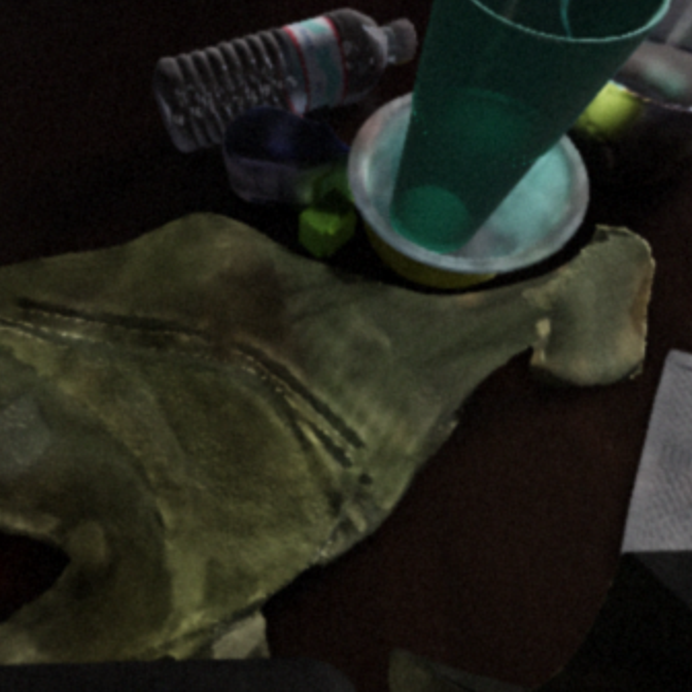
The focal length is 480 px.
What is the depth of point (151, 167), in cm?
36.7
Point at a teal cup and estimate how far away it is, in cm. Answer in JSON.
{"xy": [557, 9], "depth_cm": 23.2}
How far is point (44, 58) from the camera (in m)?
0.419
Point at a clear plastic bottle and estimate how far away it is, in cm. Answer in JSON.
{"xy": [194, 85], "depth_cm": 31.8}
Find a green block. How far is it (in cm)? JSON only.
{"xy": [332, 227], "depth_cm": 30.7}
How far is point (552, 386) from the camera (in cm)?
29.0
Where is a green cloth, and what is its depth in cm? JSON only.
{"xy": [97, 373], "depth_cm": 24.8}
